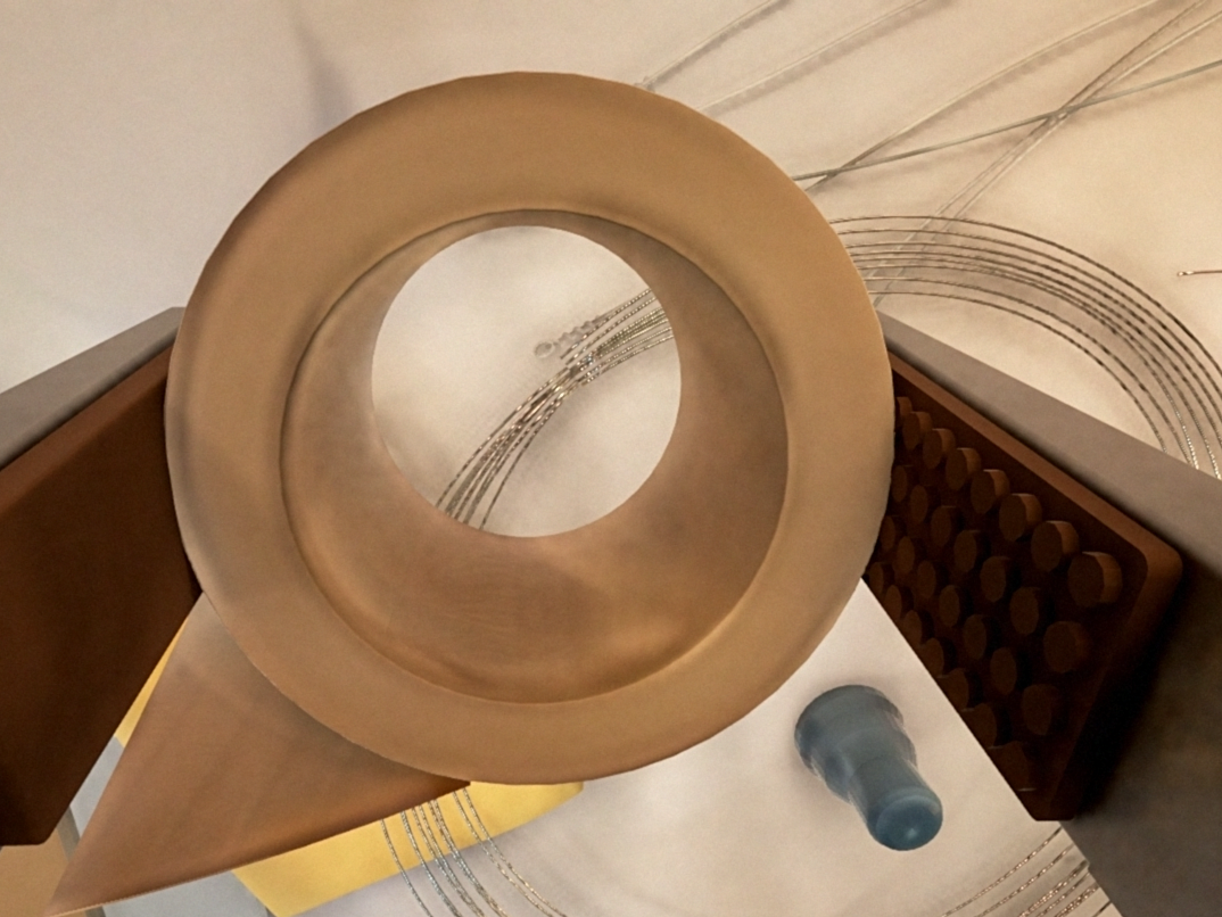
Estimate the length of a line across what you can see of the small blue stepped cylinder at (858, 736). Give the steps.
True size ≈ 2.6 cm
Opposite edges: (806, 768), (900, 712)
Apparent size = sqrt((900 - 806)^2 + (768 - 712)^2) = 109 px
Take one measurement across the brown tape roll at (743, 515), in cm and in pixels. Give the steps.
True size ≈ 5.9 cm
Opposite edges: (335, 126), (503, 784)
Apparent size = sqrt((503 - 335)^2 + (784 - 126)^2) = 679 px
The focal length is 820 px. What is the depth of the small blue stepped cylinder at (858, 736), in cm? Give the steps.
Distance = focal length * true size / apparent size = 820 * 2.6 / 109 = 19.6 cm
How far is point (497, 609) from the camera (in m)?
0.098
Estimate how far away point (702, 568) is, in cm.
8.7
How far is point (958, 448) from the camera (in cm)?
6.1
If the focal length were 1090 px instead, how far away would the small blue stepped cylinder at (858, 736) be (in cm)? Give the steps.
Distance = focal length * true size / apparent size = 1090 * 2.6 / 109 = 26.0 cm
